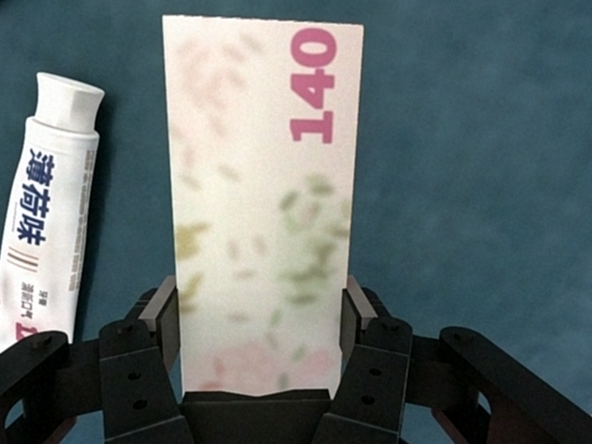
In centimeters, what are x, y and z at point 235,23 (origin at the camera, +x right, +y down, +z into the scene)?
(-1.8, -5.9, 11.3)

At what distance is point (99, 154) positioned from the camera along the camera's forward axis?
0.228 metres

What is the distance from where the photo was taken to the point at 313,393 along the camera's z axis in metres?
0.084

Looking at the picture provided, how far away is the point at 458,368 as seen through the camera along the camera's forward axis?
98 mm

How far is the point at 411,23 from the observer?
0.732 ft

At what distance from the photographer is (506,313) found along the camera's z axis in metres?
0.274

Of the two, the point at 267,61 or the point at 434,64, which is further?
the point at 434,64

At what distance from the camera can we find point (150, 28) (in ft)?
0.700

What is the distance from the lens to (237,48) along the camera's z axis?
0.376ft

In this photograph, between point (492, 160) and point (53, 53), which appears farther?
point (492, 160)

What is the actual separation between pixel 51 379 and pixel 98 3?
0.201 meters

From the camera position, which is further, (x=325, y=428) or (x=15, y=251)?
(x=15, y=251)

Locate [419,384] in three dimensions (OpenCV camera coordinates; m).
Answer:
(0.033, 0.043, 0.105)

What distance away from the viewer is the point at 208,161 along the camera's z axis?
0.122 meters

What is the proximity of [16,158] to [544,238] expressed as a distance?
33.6 cm

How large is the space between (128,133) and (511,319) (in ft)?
0.924

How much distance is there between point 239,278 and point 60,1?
7.53 inches
